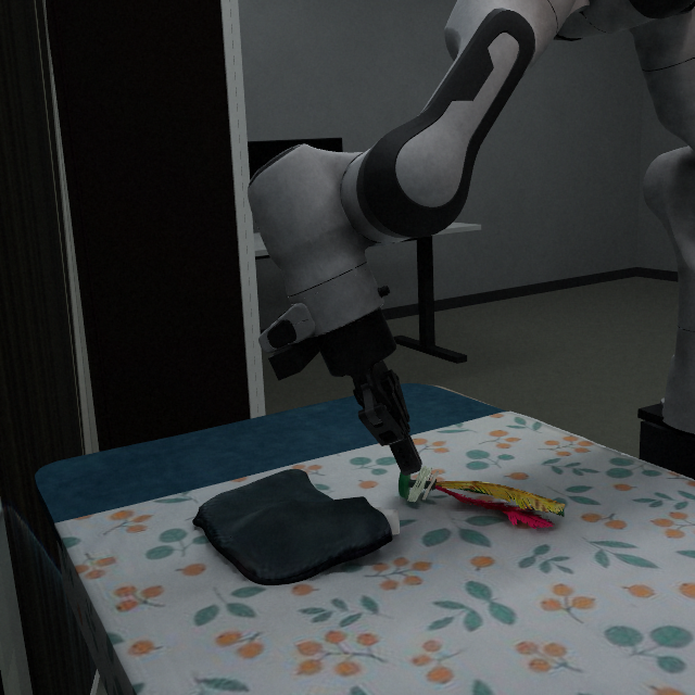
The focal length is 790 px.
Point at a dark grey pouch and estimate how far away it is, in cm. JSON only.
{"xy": [299, 518], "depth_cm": 82.3}
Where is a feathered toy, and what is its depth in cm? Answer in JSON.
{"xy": [466, 485], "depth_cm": 91.6}
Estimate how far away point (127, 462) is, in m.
1.117
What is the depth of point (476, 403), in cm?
129.1
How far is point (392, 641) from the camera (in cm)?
67.8
